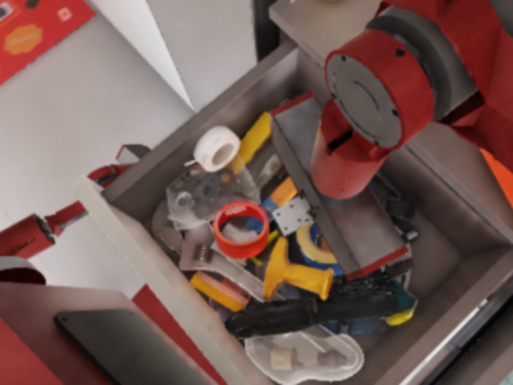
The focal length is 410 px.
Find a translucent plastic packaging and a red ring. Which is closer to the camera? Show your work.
Translucent plastic packaging: at (275, 361), depth ≈ 45.8 cm
Red ring: at (221, 218), depth ≈ 51.5 cm
Compare the depths: 45.8 < 51.5
Closer: translucent plastic packaging
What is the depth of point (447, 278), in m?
0.502
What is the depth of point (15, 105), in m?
1.533
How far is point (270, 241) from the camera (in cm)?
50.4
